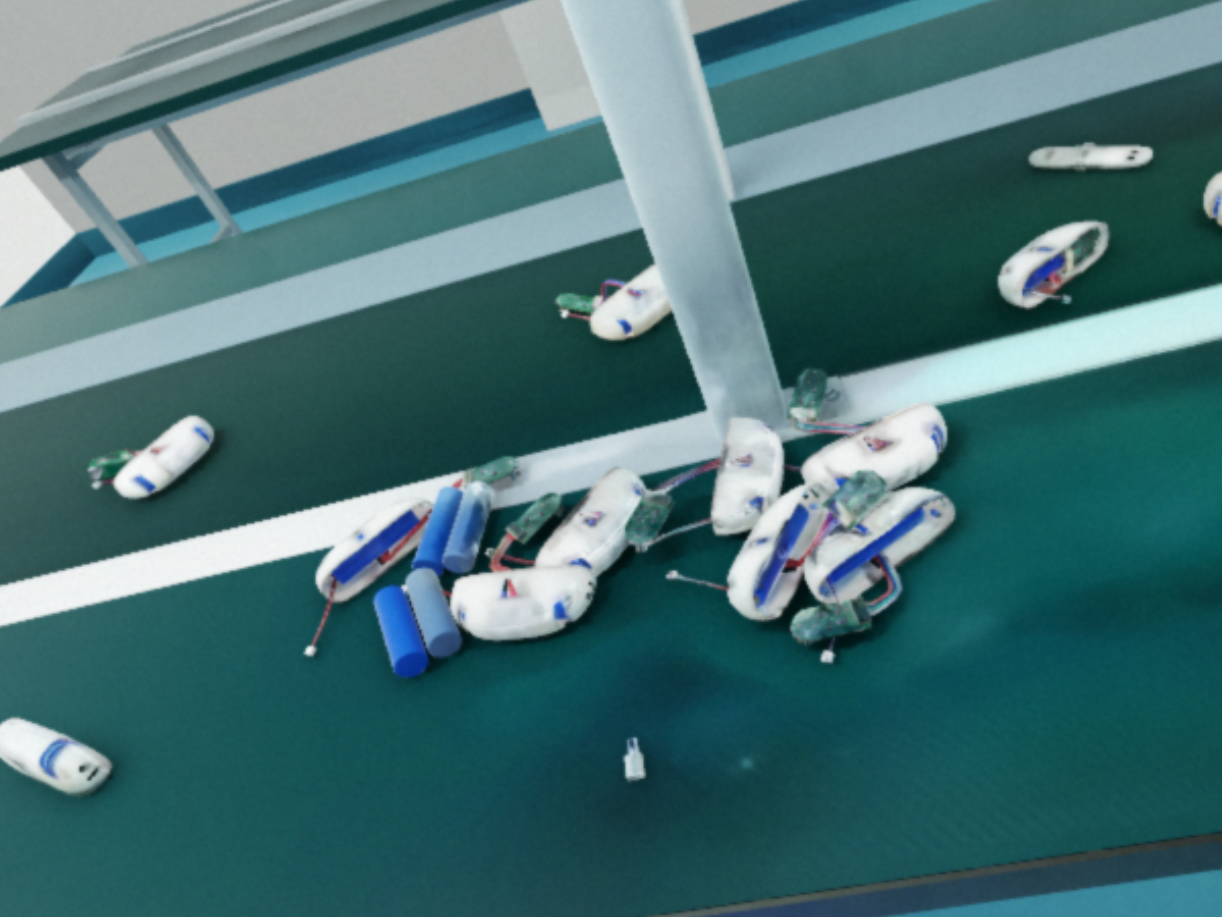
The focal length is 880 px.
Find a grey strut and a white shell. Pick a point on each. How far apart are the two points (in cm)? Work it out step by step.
Grey strut: at (660, 149), depth ≈ 48.5 cm
White shell: at (1070, 245), depth ≈ 64.2 cm
Gap across the image ≈ 29.3 cm
Depth gap = 64.2 - 48.5 = 15.7 cm
Straight-line distance = √(gap across the image² + depth gap²) = √(29.3² + 15.7²) = 33.2 cm
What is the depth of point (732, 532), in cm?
55.5
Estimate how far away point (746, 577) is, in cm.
49.5
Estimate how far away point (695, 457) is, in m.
0.628
